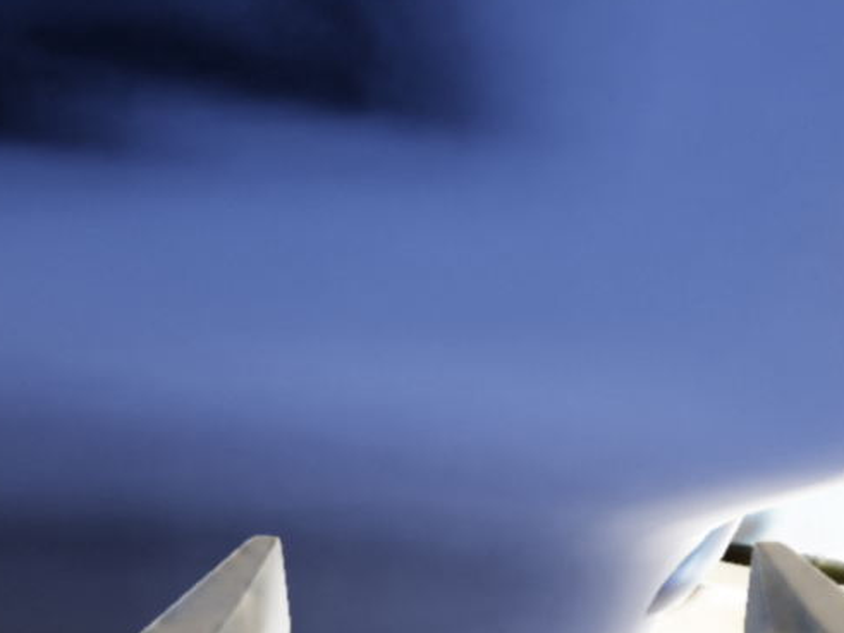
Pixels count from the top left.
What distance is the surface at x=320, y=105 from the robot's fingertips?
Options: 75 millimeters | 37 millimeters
75 millimeters
